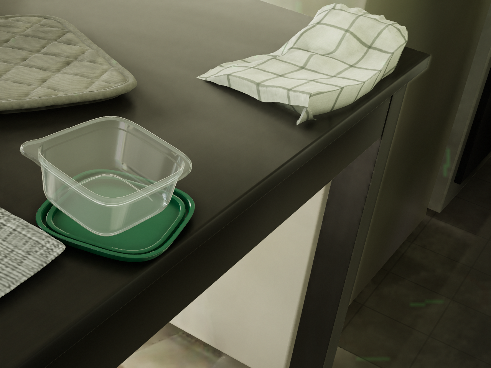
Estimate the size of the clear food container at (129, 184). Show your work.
True size ≈ 9.0 cm
Edges: (51, 134), (163, 210)
Size in pixels = sqrt((163 - 51)^2 + (210 - 134)^2) = 135 px
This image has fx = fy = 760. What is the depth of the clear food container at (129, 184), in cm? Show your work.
Depth = focal length * true size / size in pixels = 760 * 9.0 / 135 = 50.7 cm
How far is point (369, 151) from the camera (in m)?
0.924
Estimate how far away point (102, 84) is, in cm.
66.9
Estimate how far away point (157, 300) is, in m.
0.548
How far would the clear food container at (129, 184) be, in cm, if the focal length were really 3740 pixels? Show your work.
Depth = focal length * true size / size in pixels = 3740 * 9.0 / 135 = 249.3 cm
